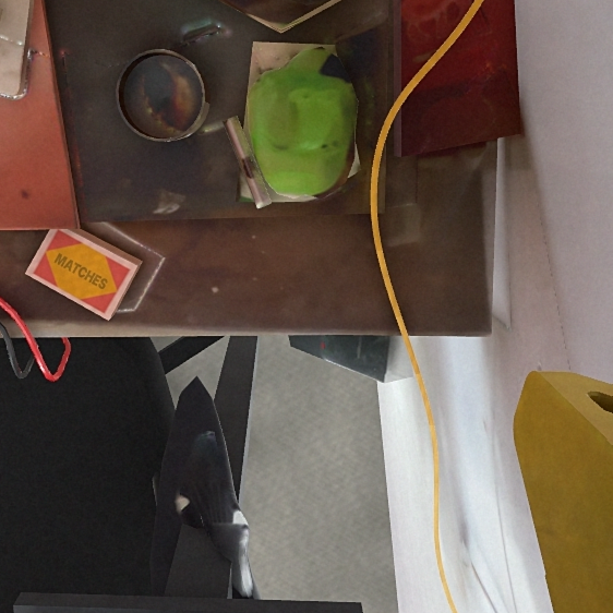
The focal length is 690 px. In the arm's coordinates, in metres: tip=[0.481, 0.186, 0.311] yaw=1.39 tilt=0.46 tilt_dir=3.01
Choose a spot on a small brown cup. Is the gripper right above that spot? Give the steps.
Small brown cup: pixel (182, 95)
Where the gripper would land: (257, 210)
Error right in the picture ≈ -0.036 m
Error up in the picture ≈ 0.057 m
Picture right, in the arm's axes = (cos(yaw), sin(yaw)) = (cos(1.39), sin(1.39)) = (0.180, 0.984)
Picture up, in the arm's axes = (-sin(yaw), cos(yaw)) = (-0.984, 0.180)
Move = error right · picture right + error up · picture up = -0.036 · (0.180, 0.984) + 0.057 · (-0.984, 0.180) = (-0.063, -0.025) m
Goal = tip + move = (0.481, 0.186) + (-0.063, -0.025) = (0.418, 0.161) m
Distance to move = √((-0.063)² + (-0.025)²) = 0.068 m
Lined up (within 0.02 m)? 0.068 ≥ 0.02, so no
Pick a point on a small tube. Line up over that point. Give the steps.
Small tube: pixel (254, 173)
Where the gripper would land: (257, 210)
Error right in the picture ≈ -0.002 m
Error up in the picture ≈ 0.020 m
Picture right, in the arm's axes = (cos(yaw), sin(yaw)) = (cos(1.39), sin(1.39)) = (0.180, 0.984)
Picture up, in the arm's axes = (-sin(yaw), cos(yaw)) = (-0.984, 0.180)
Move = error right · picture right + error up · picture up = -0.002 · (0.180, 0.984) + 0.020 · (-0.984, 0.180) = (-0.020, 0.002) m
Goal = tip + move = (0.481, 0.186) + (-0.020, 0.002) = (0.461, 0.188) m
Distance to move = √((-0.020)² + 0.002²) = 0.02010 m
Lined up already (within 0.02 m)? 0.02010 ≥ 0.02, so no
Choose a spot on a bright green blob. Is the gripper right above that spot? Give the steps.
Bright green blob: pixel (311, 142)
Where the gripper would land: (257, 210)
Error right in the picture ≈ 0.027 m
Error up in the picture ≈ 0.035 m
Picture right, in the arm's axes = (cos(yaw), sin(yaw)) = (cos(1.39), sin(1.39)) = (0.180, 0.984)
Picture up, in the arm's axes = (-sin(yaw), cos(yaw)) = (-0.984, 0.180)
Move = error right · picture right + error up · picture up = 0.027 · (0.180, 0.984) + 0.035 · (-0.984, 0.180) = (-0.030, 0.033) m
Goal = tip + move = (0.481, 0.186) + (-0.030, 0.033) = (0.451, 0.219) m
Distance to move = √((-0.030)² + 0.033²) = 0.045 m
Lined up (within 0.02 m)? 0.045 ≥ 0.02, so no
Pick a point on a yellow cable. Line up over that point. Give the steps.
Yellow cable: pixel (376, 157)
Where the gripper would land: (257, 210)
Error right in the picture ≈ 0.057 m
Error up in the picture ≈ 0.029 m
Picture right, in the arm's axes = (cos(yaw), sin(yaw)) = (cos(1.39), sin(1.39)) = (0.180, 0.984)
Picture up, in the arm's axes = (-sin(yaw), cos(yaw)) = (-0.984, 0.180)
Move = error right · picture right + error up · picture up = 0.057 · (0.180, 0.984) + 0.029 · (-0.984, 0.180) = (-0.018, 0.061) m
Goal = tip + move = (0.481, 0.186) + (-0.018, 0.061) = (0.463, 0.247) m
Distance to move = √((-0.018)² + 0.061²) = 0.064 m
Lined up already (within 0.02 m)? 0.064 ≥ 0.02, so no
